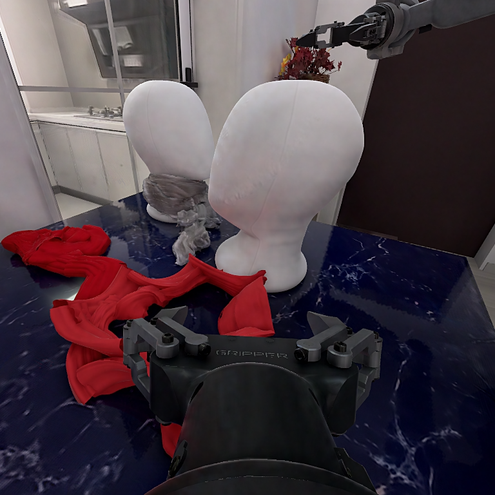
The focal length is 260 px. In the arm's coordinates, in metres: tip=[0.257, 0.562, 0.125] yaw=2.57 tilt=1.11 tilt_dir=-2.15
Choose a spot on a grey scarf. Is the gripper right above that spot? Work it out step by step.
Grey scarf: pixel (193, 207)
Where the gripper would land: (240, 376)
Gap right in the image ≈ -0.116 m
Gap up in the image ≈ 0.369 m
Image right, in the arm's axes = (cos(yaw), sin(yaw)) = (cos(2.57), sin(2.57)) = (-0.841, 0.541)
Image up, in the arm's axes = (-sin(yaw), cos(yaw)) = (-0.541, -0.841)
Move = gap right × image right + gap up × image up = -0.116 × (-0.841, 0.541) + 0.369 × (-0.541, -0.841) = (-0.102, -0.373) m
Target = tip + move = (0.257, 0.562) + (-0.102, -0.373) = (0.155, 0.189) m
Length of the move = √((-0.102)² + (-0.373)²) = 0.387 m
Lined up (within 0.02 m)? 0.387 ≥ 0.02, so no
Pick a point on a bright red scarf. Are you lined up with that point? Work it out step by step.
Bright red scarf: pixel (78, 244)
Where the gripper would land: (240, 376)
Gap right in the image ≈ -0.295 m
Gap up in the image ≈ 0.209 m
Image right, in the arm's axes = (cos(yaw), sin(yaw)) = (cos(2.57), sin(2.57)) = (-0.841, 0.541)
Image up, in the arm's axes = (-sin(yaw), cos(yaw)) = (-0.541, -0.841)
Move = gap right × image right + gap up × image up = -0.295 × (-0.841, 0.541) + 0.209 × (-0.541, -0.841) = (0.135, -0.335) m
Target = tip + move = (0.257, 0.562) + (0.135, -0.335) = (0.392, 0.227) m
Length of the move = √(0.135² + (-0.335)²) = 0.361 m
Lined up (within 0.02 m)? 0.361 ≥ 0.02, so no
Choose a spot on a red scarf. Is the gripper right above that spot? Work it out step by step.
Red scarf: pixel (92, 336)
Where the gripper would land: (240, 376)
Gap right in the image ≈ -0.159 m
Gap up in the image ≈ 0.006 m
Image right, in the arm's axes = (cos(yaw), sin(yaw)) = (cos(2.57), sin(2.57)) = (-0.841, 0.541)
Image up, in the arm's axes = (-sin(yaw), cos(yaw)) = (-0.541, -0.841)
Move = gap right × image right + gap up × image up = -0.159 × (-0.841, 0.541) + 0.006 × (-0.541, -0.841) = (0.130, -0.091) m
Target = tip + move = (0.257, 0.562) + (0.130, -0.091) = (0.387, 0.471) m
Length of the move = √(0.130² + (-0.091)²) = 0.159 m
Lined up (within 0.02 m)? 0.159 ≥ 0.02, so no
